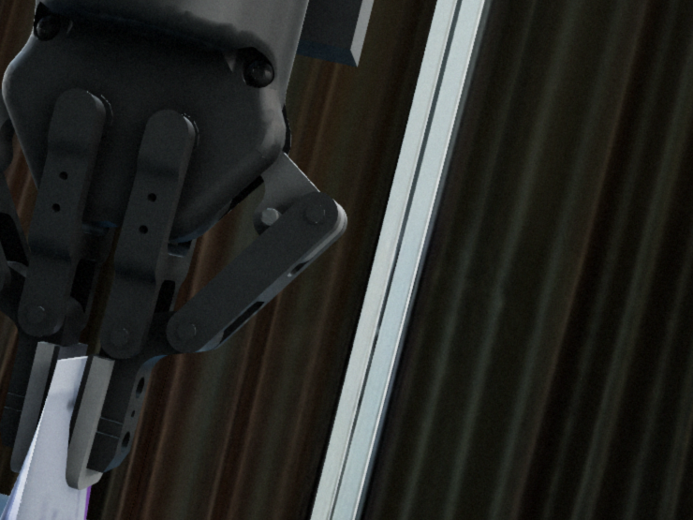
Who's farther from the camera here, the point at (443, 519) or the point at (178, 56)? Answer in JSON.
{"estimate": "point at (443, 519)"}
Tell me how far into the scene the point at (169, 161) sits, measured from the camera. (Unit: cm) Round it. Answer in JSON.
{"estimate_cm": 28}
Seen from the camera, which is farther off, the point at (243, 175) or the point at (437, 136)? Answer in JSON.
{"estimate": "point at (437, 136)"}
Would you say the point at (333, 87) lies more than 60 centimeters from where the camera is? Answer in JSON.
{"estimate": true}
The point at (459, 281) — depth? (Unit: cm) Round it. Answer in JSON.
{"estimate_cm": 97}
